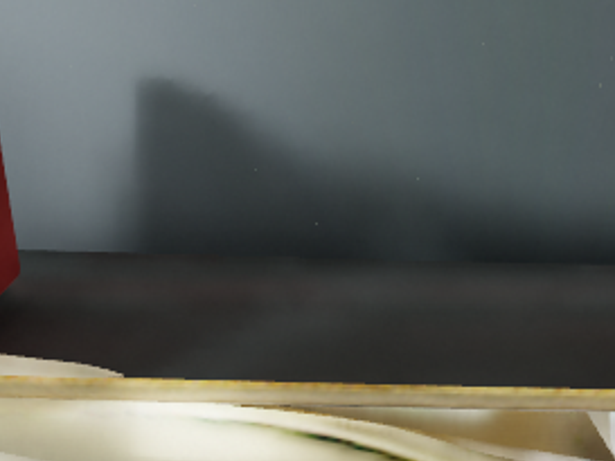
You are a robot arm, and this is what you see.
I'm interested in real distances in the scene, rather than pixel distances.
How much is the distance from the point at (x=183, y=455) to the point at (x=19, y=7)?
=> Approximately 6.9 cm.
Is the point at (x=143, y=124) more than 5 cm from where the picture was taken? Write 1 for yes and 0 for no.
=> 1
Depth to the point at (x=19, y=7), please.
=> The point at (x=19, y=7) sits about 12.5 cm away.
